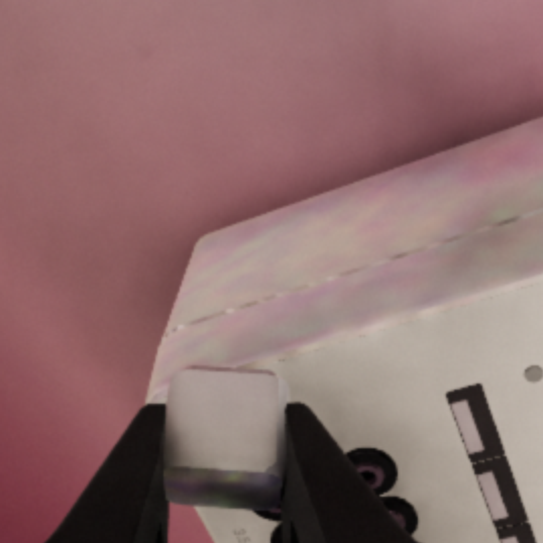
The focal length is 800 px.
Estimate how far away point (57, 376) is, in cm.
23.3
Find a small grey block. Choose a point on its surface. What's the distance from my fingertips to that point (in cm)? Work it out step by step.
Where the fingertips would meet: pixel (224, 438), depth: about 10.9 cm
Small grey block: pixel (227, 445), depth: about 9.8 cm
Forward = object depth - fingertip depth = 9.8 - 10.9 = -1.1 cm
Right of the fingertips: about 0.0 cm
Down from the fingertips: about -0.2 cm
Straight-line distance = sqrt(forward^2 + right^2 + down^2) = sqrt((-1.1)^2 + 0.0^2 + (-0.2)^2) = 1.1 cm
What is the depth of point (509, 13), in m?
0.179
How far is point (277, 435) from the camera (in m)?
0.099
